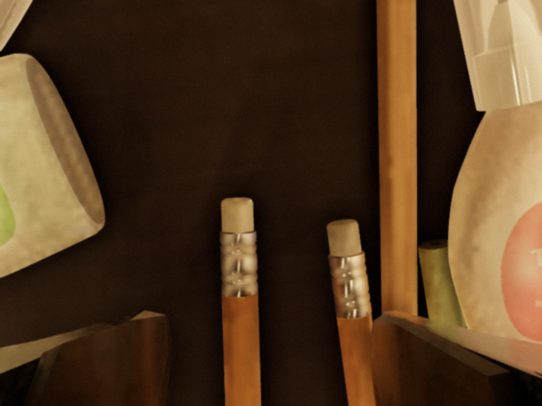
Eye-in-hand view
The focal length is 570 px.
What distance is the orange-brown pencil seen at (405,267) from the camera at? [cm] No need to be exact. Depth: 11 cm.
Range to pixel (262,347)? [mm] 124 mm from the camera.
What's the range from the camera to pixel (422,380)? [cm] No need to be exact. The camera is 7 cm from pixel (422,380).
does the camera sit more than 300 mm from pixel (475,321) No.
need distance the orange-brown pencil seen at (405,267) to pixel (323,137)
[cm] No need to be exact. ~3 cm
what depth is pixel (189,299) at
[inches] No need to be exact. It's about 5 in away.
